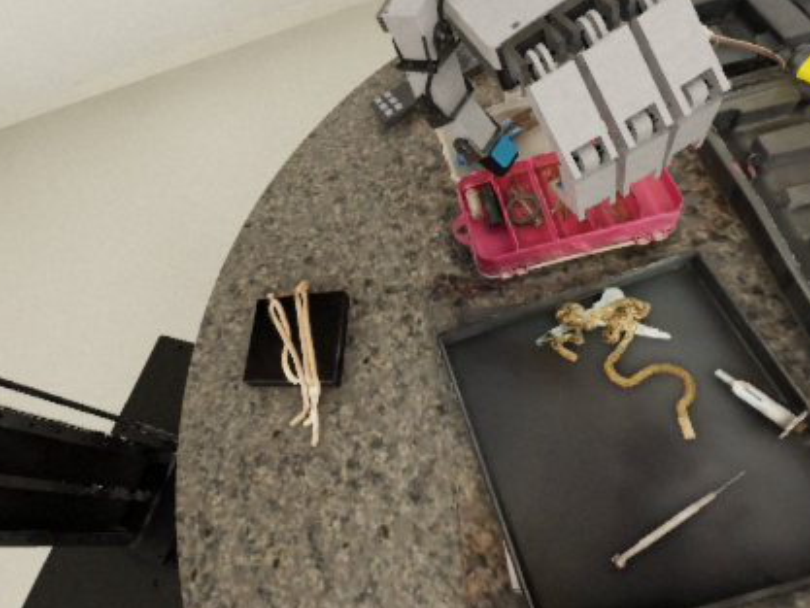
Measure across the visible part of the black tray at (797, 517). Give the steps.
Actual size ≈ 22.8 cm
Edges: (493, 507), (808, 402)
Size in pixels = √((808 − 493)² + (507 − 402)²) = 332 px
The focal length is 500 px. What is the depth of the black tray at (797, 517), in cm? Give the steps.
Depth = focal length × actual size ÷ size in pixels = 500 × 22.8 ÷ 332 = 34.3 cm
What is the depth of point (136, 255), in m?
1.610
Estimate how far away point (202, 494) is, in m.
0.427
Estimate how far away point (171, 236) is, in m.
1.612
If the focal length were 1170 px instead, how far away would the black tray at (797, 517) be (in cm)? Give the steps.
Depth = focal length × actual size ÷ size in pixels = 1170 × 22.8 ÷ 332 = 80.3 cm
